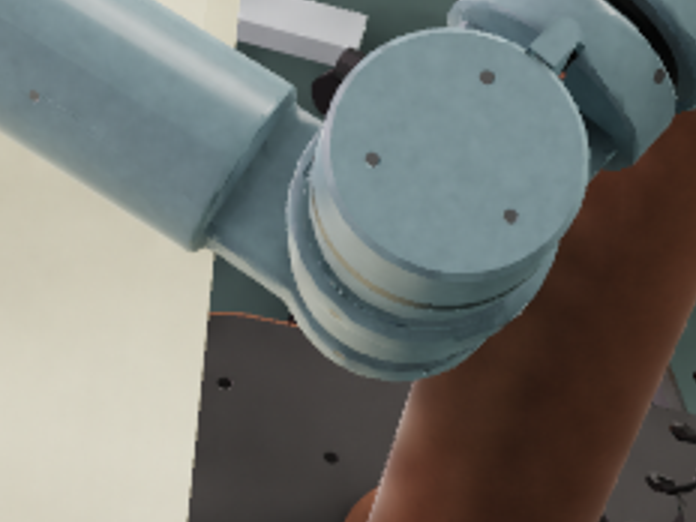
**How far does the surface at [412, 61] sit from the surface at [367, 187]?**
39 mm.

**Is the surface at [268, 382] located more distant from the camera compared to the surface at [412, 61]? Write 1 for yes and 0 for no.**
1

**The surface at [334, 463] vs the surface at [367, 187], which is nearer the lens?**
The surface at [367, 187].

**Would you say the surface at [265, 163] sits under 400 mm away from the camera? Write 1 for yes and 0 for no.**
0

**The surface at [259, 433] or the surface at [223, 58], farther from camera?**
The surface at [259, 433].

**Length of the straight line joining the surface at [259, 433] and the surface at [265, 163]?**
1076 mm.

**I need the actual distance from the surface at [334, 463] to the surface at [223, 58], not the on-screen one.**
1088 mm.

